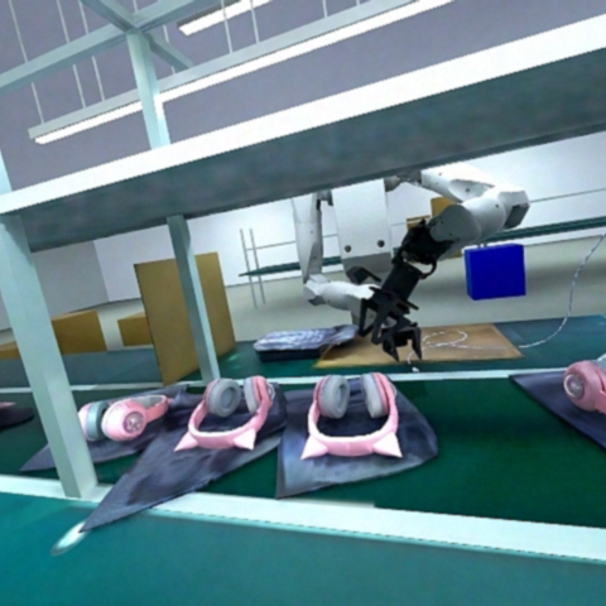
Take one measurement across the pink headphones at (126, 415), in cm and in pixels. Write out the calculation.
Physical size ~ 9.1 cm
Opposite edges: (125, 399), (130, 440)
Apparent size = sqrt((130 - 125)**2 + (440 - 399)**2) = 41 px
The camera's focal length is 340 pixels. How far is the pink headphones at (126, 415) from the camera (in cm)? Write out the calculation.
Distance from the camera = focal length * physical size / apparent size = 340 * 9.1 / 41 = 75.5 cm
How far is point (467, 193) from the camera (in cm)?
104.6
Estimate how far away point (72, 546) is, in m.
0.505
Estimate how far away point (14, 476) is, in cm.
71.8
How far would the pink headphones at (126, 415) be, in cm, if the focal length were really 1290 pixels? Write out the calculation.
Distance from the camera = focal length * physical size / apparent size = 1290 * 9.1 / 41 = 286.3 cm
